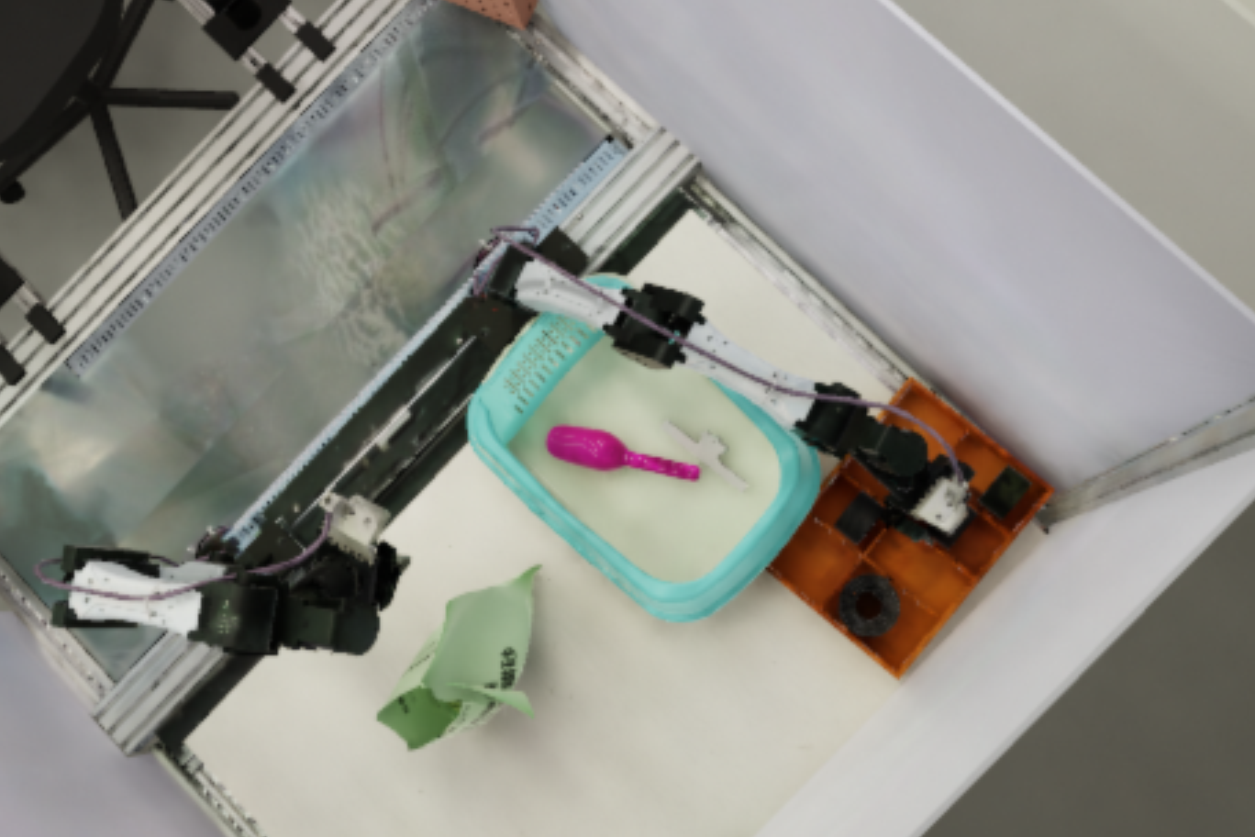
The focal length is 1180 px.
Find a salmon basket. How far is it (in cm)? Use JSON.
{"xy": [496, 1], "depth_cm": 175.2}
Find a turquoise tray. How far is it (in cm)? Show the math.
Pixel: (689, 563)
Opposite edges: (509, 345), (770, 562)
Size in pixels = √((770 − 509)² + (562 − 345)²) = 339 px
True size ≈ 47.8 cm
Depth = focal length × true size ÷ size in pixels = 1180 × 47.8 ÷ 339 = 166.4 cm
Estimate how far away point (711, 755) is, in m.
1.685
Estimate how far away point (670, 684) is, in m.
1.700
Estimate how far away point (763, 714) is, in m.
1.681
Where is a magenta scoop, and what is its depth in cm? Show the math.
Pixel: (565, 436)
Opposite edges: (548, 440), (701, 470)
Size in pixels = √((701 − 548)² + (470 − 440)²) = 156 px
True size ≈ 23.0 cm
Depth = focal length × true size ÷ size in pixels = 1180 × 23.0 ÷ 156 = 174.0 cm
